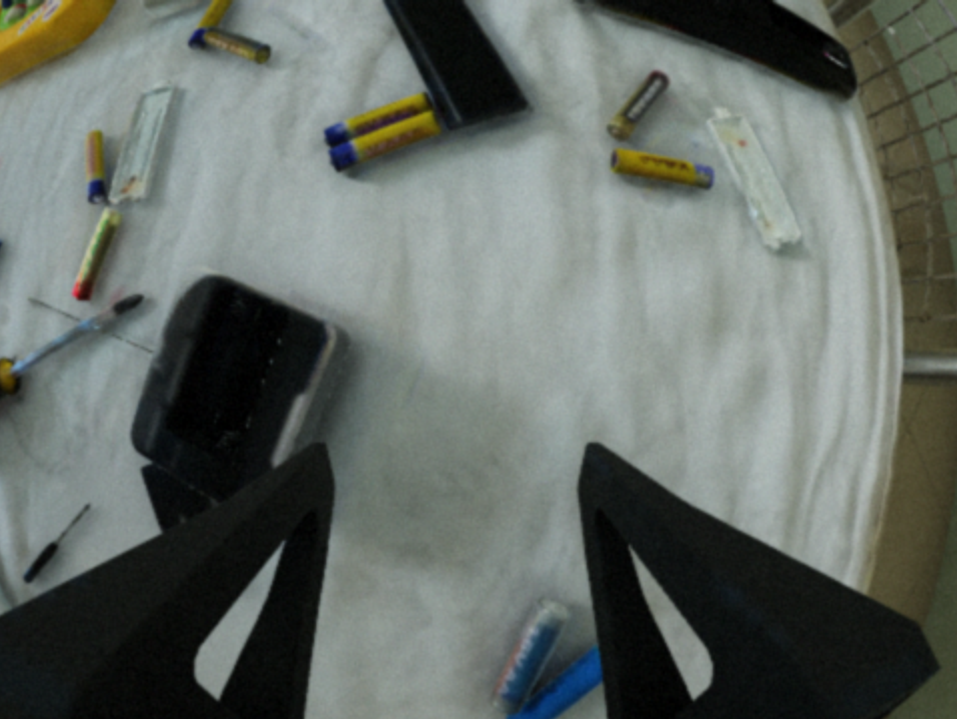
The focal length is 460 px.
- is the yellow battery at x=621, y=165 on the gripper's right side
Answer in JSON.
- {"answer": true}
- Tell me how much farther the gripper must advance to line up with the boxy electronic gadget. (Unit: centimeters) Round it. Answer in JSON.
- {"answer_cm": 5}
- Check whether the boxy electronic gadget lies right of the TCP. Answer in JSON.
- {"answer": false}
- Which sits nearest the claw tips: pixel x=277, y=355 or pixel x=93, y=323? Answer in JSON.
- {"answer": "pixel x=277, y=355"}
